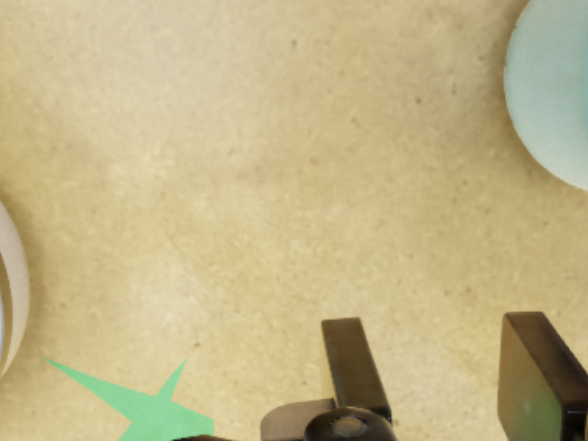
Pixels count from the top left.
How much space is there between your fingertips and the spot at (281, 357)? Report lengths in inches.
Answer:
8.7 in
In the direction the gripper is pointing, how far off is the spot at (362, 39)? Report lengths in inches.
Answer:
8.6 in
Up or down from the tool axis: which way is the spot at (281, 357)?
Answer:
down
